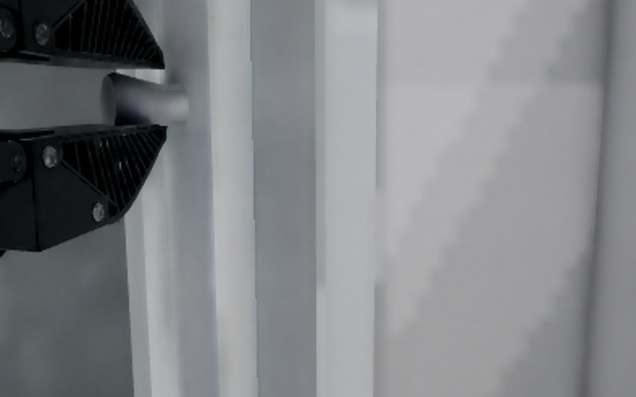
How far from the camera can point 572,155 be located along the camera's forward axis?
38.8 centimetres

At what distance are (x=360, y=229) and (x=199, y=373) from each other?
0.09 m

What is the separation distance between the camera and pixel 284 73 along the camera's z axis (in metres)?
0.14

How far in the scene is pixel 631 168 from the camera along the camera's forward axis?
0.39m

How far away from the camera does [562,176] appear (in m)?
0.39

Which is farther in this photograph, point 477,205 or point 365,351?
point 477,205

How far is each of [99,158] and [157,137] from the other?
3.5 cm

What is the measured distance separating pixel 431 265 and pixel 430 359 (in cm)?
5.4

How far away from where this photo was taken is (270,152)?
0.15 metres

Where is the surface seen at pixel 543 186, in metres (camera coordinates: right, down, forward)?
(0.139, -0.008, 0.375)

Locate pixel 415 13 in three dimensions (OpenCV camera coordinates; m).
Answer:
(0.048, -0.091, 0.301)

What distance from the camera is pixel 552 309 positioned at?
398 millimetres

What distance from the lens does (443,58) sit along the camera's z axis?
315 mm

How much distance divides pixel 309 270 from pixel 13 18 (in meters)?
0.08

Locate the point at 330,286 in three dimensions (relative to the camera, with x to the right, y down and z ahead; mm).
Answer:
(3, 20, 139)

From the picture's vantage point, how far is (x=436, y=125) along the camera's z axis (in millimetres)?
319

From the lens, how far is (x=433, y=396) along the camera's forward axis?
345mm

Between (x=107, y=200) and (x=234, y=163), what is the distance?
0.04 metres

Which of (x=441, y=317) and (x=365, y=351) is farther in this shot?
(x=441, y=317)

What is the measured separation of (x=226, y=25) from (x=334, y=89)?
2.10 inches
